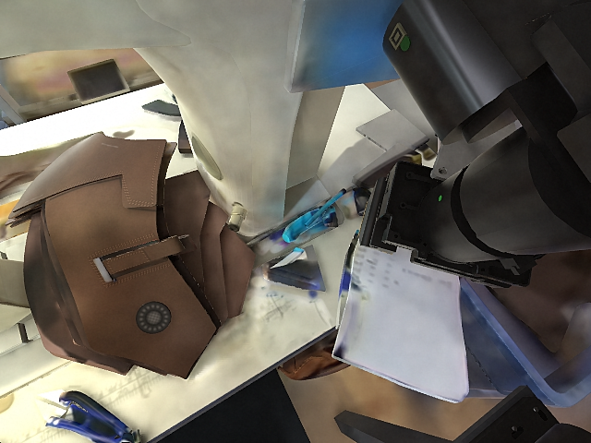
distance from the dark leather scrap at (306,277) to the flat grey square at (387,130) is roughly 0.308 m
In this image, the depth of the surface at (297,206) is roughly 0.434 m.
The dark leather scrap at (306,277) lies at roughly 0.387 m from the camera.
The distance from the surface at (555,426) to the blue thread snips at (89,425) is 0.407 m.
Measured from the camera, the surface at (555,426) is 0.217 m away.
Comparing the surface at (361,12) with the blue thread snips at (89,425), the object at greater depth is the blue thread snips at (89,425).
